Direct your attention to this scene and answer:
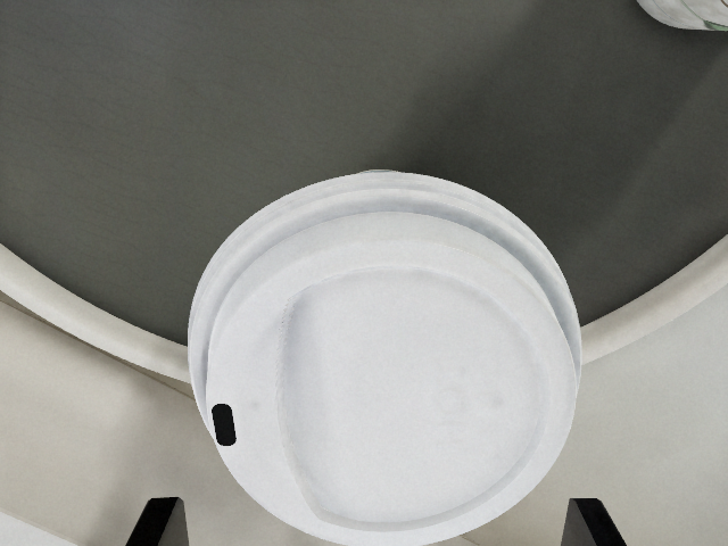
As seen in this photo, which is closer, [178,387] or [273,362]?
[273,362]

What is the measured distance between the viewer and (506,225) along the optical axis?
0.11m

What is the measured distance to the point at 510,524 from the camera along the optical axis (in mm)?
315

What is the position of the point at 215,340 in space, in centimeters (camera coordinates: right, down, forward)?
(-3.0, 1.4, 10.7)

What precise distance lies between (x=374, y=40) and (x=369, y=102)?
2.3 cm

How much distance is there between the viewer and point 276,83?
0.21 meters

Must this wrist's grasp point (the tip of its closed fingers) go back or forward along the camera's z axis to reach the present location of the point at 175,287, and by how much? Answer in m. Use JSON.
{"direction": "forward", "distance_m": 0.105}

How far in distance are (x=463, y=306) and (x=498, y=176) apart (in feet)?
0.43

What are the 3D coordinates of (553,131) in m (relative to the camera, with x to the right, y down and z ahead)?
(0.076, -0.057, 0.215)

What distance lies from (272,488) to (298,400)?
0.02 metres

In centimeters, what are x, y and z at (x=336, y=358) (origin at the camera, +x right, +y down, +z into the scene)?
(-0.6, 1.8, 10.9)

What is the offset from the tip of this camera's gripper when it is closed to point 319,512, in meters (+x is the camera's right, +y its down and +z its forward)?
(-0.012, 0.001, -0.012)

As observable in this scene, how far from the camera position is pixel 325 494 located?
12.1cm

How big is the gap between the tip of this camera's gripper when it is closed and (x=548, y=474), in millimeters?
207

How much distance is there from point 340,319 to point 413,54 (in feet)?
0.45

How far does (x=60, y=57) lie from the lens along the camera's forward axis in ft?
0.67

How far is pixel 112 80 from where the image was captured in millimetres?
208

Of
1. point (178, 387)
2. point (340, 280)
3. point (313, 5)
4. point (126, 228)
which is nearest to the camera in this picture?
point (340, 280)

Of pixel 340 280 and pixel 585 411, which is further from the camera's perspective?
pixel 585 411

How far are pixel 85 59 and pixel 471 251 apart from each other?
0.18 meters

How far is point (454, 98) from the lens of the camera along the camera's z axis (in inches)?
8.28

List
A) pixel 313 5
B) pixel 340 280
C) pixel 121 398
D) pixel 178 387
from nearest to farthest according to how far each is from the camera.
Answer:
1. pixel 340 280
2. pixel 313 5
3. pixel 121 398
4. pixel 178 387

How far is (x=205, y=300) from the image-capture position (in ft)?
0.38

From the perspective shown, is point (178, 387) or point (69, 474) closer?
point (69, 474)

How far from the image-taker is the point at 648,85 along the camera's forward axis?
0.684 ft

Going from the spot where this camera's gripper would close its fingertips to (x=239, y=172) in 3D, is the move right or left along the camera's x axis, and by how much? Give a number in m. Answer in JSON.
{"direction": "left", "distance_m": 0.054}

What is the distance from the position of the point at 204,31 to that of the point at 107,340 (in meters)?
0.14
